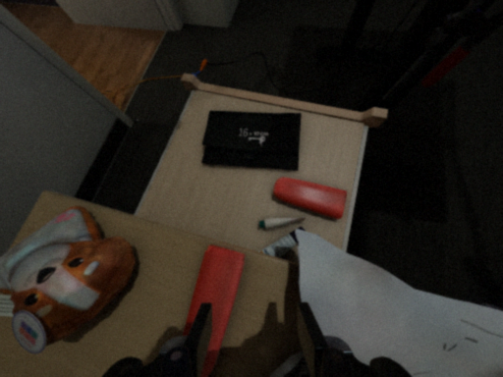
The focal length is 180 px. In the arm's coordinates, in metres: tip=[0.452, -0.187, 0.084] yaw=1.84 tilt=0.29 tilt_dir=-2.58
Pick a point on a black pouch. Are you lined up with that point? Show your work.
Black pouch: at (224, 142)
Spot straight below the gripper: (259, 288)
Error right in the picture ≈ -0.060 m
Error up in the picture ≈ 0.216 m
Picture right, in the arm's axes = (cos(yaw), sin(yaw)) = (cos(1.84), sin(1.84)) = (-0.266, 0.964)
Picture up, in the arm's axes = (-sin(yaw), cos(yaw)) = (-0.964, -0.266)
Move = error right * picture right + error up * picture up = -0.060 * (-0.266, 0.964) + 0.216 * (-0.964, -0.266) = (-0.192, -0.115) m
Goal = tip + move = (0.452, -0.187) + (-0.192, -0.115) = (0.260, -0.302) m
Length of the move = sqrt((-0.192)^2 + (-0.115)^2) = 0.224 m
Lined up (within 0.02 m)? 0.224 >= 0.02, so no
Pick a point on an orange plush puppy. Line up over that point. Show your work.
Orange plush puppy: at (60, 257)
Spot straight below the gripper: (259, 288)
Error right in the picture ≈ -0.181 m
Error up in the picture ≈ 0.034 m
Picture right, in the arm's axes = (cos(yaw), sin(yaw)) = (cos(1.84), sin(1.84)) = (-0.266, 0.964)
Picture up, in the arm's axes = (-sin(yaw), cos(yaw)) = (-0.964, -0.266)
Move = error right * picture right + error up * picture up = -0.181 * (-0.266, 0.964) + 0.034 * (-0.964, -0.266) = (0.015, -0.184) m
Goal = tip + move = (0.452, -0.187) + (0.015, -0.184) = (0.467, -0.371) m
Length of the move = sqrt(0.015^2 + (-0.184)^2) = 0.185 m
Lined up already (within 0.02 m)? 0.185 >= 0.02, so no
